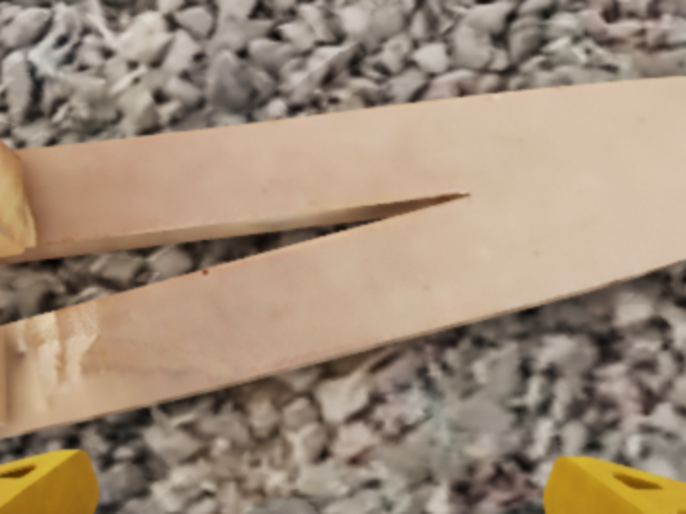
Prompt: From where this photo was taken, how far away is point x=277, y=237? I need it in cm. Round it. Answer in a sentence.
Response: I'd say 22 cm.

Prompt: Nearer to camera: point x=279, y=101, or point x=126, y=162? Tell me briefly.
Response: Closer: point x=126, y=162

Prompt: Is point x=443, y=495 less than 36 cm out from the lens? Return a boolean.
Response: True

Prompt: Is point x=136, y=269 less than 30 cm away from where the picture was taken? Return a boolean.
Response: True

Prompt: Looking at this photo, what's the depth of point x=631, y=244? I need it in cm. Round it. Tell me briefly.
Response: Somewhere near 21 cm.

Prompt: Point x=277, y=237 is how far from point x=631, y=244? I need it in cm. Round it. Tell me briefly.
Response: Approximately 15 cm.

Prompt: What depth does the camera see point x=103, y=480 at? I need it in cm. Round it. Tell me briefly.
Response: About 18 cm from the camera.

